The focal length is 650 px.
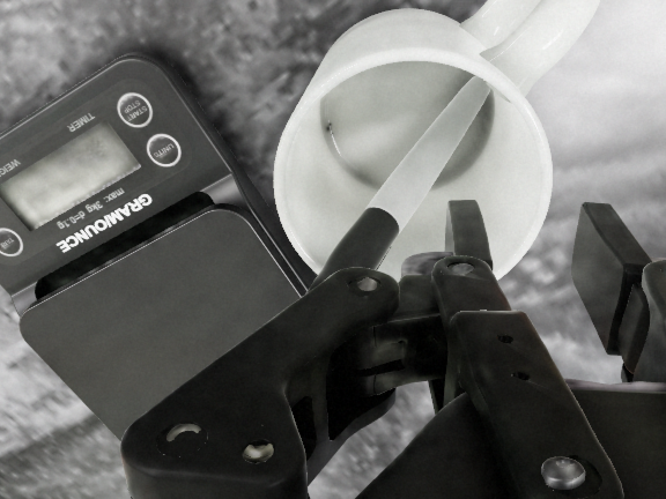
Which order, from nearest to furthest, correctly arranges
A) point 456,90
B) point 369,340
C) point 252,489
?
1. point 252,489
2. point 369,340
3. point 456,90

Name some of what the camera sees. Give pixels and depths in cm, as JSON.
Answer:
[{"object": "pen", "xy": [433, 153], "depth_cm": 22.3}]

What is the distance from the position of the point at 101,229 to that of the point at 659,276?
0.243 m

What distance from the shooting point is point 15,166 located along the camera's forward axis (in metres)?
0.286

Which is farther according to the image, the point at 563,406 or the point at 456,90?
the point at 456,90

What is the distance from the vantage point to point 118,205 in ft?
0.953

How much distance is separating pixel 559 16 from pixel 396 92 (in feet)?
0.317

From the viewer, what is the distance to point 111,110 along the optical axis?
0.271 metres

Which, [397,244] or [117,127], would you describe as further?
[117,127]

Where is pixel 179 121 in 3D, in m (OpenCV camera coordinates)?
(-0.063, -0.052, 0.271)

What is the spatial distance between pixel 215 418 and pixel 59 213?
239mm

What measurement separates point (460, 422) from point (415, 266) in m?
0.054

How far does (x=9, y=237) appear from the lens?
0.302m

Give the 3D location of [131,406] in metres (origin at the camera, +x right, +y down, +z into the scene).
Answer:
(-0.098, 0.077, 0.324)

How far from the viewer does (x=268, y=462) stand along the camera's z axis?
0.261 ft

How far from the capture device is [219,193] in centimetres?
28.1

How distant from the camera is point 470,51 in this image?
184mm

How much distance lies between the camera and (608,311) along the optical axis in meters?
0.137
